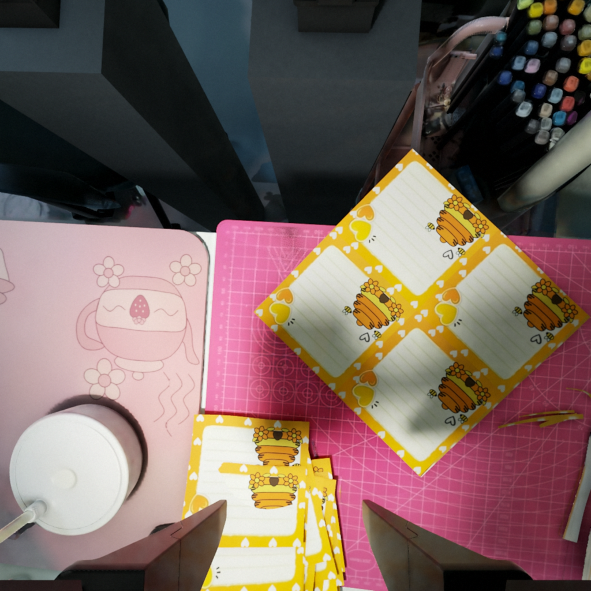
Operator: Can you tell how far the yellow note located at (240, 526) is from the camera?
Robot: ~19.7 cm.
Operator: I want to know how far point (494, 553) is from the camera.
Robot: ~20.4 cm.
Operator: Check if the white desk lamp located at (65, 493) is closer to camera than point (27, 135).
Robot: Yes.
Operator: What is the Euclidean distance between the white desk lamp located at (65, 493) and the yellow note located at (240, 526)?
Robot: ~14.0 cm.
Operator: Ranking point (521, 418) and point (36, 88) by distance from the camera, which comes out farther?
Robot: Point (36, 88).
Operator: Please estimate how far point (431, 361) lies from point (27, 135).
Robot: ~86.2 cm.
